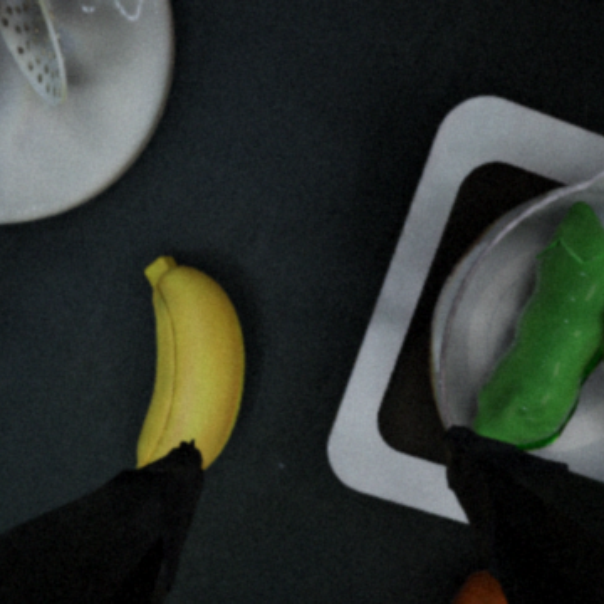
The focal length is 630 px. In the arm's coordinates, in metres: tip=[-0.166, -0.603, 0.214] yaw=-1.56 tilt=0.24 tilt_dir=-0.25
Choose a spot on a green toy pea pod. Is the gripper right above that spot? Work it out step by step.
Green toy pea pod: pixel (556, 321)
Spot straight below the gripper: (298, 338)
Gap right in the image ≈ 0.078 m
Gap up in the image ≈ 0.017 m
Image right, in the arm's axes = (cos(yaw), sin(yaw)) = (cos(-1.56), sin(-1.56)) = (0.011, -1.000)
Image up, in the arm's axes = (-sin(yaw), cos(yaw)) = (1.000, 0.011)
Move = gap right × image right + gap up × image up = 0.078 × (0.011, -1.000) + 0.017 × (1.000, 0.011) = (0.018, -0.078) m
Target = tip + move = (-0.166, -0.603) + (0.018, -0.078) = (-0.148, -0.681) m
Length of the move = √(0.018² + (-0.078)²) = 0.080 m
Lined up (within 0.02 m)? 0.080 ≥ 0.02, so no
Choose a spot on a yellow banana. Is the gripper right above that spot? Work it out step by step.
Yellow banana: pixel (187, 309)
Spot straight below the gripper: (298, 338)
Gap right in the image ≈ -0.042 m
Gap up in the image ≈ 0.019 m
Image right, in the arm's axes = (cos(yaw), sin(yaw)) = (cos(-1.56), sin(-1.56)) = (0.011, -1.000)
Image up, in the arm's axes = (-sin(yaw), cos(yaw)) = (1.000, 0.011)
Move = gap right × image right + gap up × image up = -0.042 × (0.011, -1.000) + 0.019 × (1.000, 0.011) = (0.019, 0.042) m
Target = tip + move = (-0.166, -0.603) + (0.019, 0.042) = (-0.147, -0.561) m
Length of the move = √(0.019² + 0.042²) = 0.046 m
Lined up (within 0.02 m)? 0.046 ≥ 0.02, so no
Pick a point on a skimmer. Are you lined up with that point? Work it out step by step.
Skimmer: pixel (54, 79)
Spot straight below the gripper: (298, 338)
Gap right in the image ≈ -0.079 m
Gap up in the image ≈ 0.099 m
Image right, in the arm's axes = (cos(yaw), sin(yaw)) = (cos(-1.56), sin(-1.56)) = (0.011, -1.000)
Image up, in the arm's axes = (-sin(yaw), cos(yaw)) = (1.000, 0.011)
Move = gap right × image right + gap up × image up = -0.079 × (0.011, -1.000) + 0.099 × (1.000, 0.011) = (0.098, 0.080) m
Target = tip + move = (-0.166, -0.603) + (0.098, 0.080) = (-0.068, -0.523) m
Length of the move = √(0.098² + 0.080²) = 0.127 m
Lined up (within 0.02 m)? 0.127 ≥ 0.02, so no
